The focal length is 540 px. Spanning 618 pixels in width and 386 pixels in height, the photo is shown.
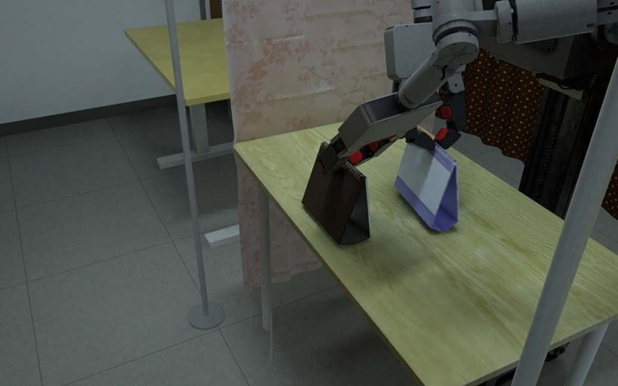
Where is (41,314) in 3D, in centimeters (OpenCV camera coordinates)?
(-101.0, 46.0, 204.5)

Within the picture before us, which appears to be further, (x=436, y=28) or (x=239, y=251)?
(x=239, y=251)

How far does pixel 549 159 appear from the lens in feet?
5.228

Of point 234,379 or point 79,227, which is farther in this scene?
point 79,227

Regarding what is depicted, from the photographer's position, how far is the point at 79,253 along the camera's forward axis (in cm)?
235.9

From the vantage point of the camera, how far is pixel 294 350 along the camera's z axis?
1917mm

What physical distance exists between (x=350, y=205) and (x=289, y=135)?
1.912 ft

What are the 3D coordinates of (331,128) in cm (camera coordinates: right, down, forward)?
(7.1, -21.0, 174.8)

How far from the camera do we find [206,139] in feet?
9.978

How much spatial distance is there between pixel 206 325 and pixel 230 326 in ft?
0.289

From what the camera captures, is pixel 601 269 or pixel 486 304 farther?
pixel 601 269

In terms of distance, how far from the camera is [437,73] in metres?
0.860

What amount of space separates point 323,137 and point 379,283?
68.0 cm

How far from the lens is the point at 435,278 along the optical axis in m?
1.136

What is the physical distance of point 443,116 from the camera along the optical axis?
1259 millimetres

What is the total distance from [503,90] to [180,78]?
206.7 centimetres

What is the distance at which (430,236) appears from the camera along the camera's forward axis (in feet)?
4.132
